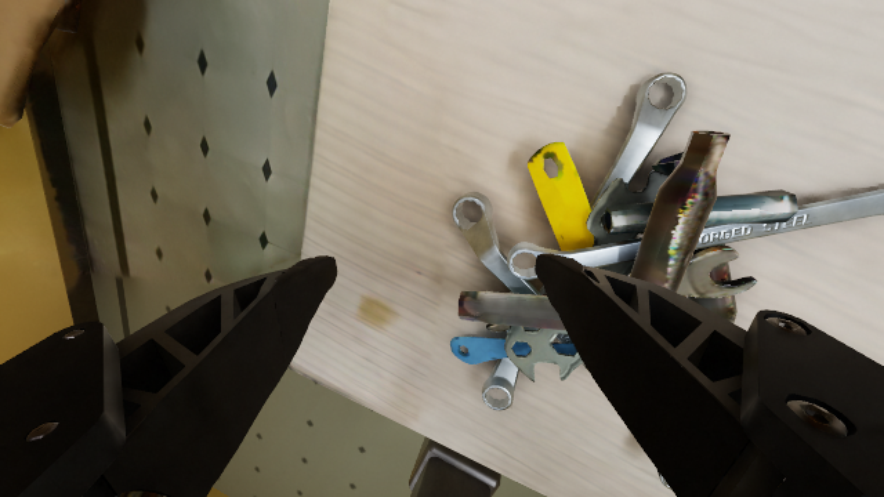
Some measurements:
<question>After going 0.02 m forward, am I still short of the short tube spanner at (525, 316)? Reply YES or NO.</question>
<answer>YES</answer>
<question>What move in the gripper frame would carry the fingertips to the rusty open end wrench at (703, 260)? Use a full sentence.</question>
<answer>It's 0.143 m to the right, 0.012 m down and 0.032 m forward.</answer>
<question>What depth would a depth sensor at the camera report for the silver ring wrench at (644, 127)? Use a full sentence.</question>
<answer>Along the camera's viewing axis, the silver ring wrench at (644, 127) is 0.159 m out.</answer>
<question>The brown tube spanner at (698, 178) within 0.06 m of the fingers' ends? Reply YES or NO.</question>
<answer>NO</answer>
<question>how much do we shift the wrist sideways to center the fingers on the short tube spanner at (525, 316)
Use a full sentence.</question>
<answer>Seen from the wrist camera, the short tube spanner at (525, 316) is offset from the fingertips by 0.053 m to the right.</answer>
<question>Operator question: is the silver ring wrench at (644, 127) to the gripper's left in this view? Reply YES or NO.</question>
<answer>NO</answer>
